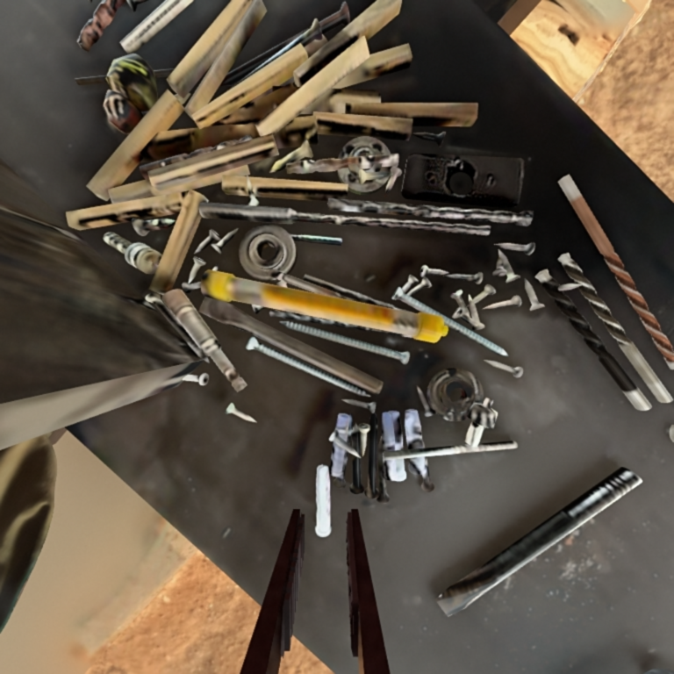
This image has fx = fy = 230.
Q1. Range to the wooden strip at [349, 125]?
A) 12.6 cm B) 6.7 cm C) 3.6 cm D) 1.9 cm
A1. A

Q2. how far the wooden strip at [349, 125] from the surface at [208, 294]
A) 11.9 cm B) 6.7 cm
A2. A

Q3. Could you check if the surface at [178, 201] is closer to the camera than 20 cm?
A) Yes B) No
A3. A

